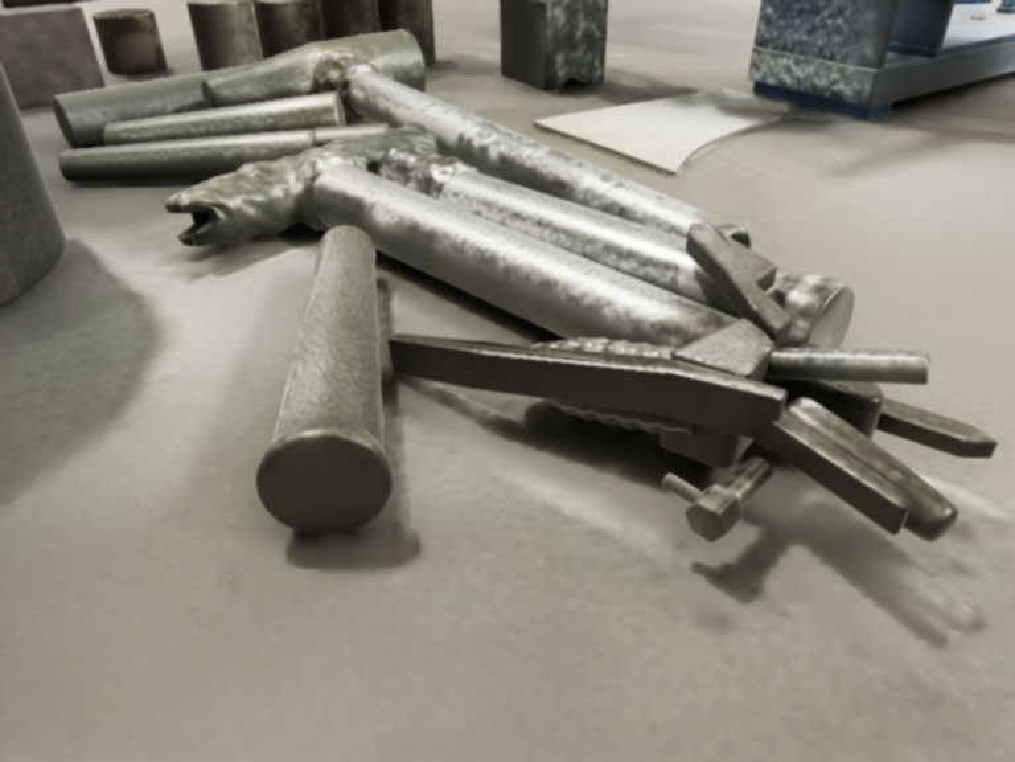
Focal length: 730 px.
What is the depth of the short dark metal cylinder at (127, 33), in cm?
57.5
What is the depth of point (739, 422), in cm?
15.7
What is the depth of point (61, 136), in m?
0.426
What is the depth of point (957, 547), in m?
0.159
